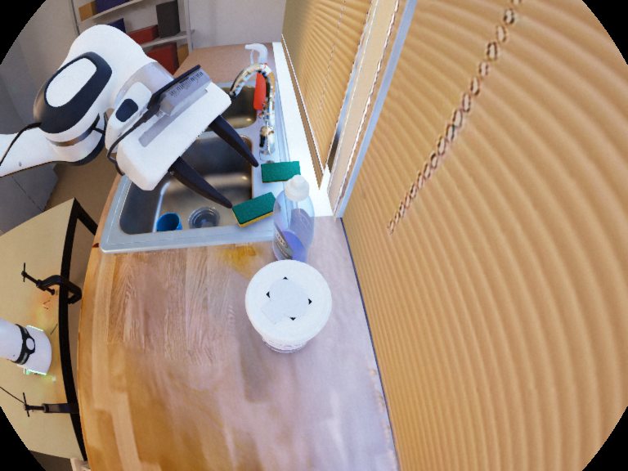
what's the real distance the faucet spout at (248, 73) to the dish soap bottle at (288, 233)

approx 49.5cm

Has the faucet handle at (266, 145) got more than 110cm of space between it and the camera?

No

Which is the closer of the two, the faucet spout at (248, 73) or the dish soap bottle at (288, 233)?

The dish soap bottle is closest.

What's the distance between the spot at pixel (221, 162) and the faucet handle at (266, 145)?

Roughly 24.7cm.

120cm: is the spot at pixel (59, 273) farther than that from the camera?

No

